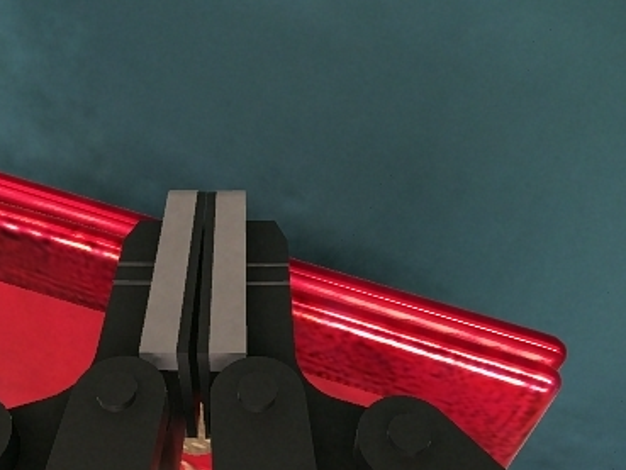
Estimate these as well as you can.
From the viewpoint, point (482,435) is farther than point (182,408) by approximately forty-three millimetres.
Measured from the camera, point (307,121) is one hundred seventy-nine millimetres away.
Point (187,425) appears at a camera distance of one hundred one millimetres.
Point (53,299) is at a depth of one hundred forty-five millimetres.
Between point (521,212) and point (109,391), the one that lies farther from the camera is point (521,212).
